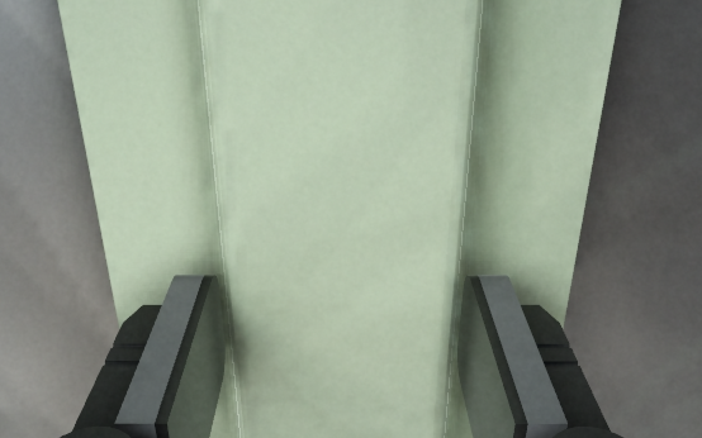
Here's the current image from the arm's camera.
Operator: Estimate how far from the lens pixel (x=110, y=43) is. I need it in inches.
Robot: That's 4.0 in.
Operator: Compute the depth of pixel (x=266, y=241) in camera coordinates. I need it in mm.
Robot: 108 mm from the camera.
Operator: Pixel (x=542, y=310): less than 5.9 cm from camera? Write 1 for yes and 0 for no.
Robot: 0
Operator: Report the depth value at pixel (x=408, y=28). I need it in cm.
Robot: Roughly 9.3 cm from the viewpoint.
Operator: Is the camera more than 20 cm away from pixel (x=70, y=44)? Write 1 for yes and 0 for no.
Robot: 0
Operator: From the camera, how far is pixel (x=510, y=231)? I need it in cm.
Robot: 11.8 cm.
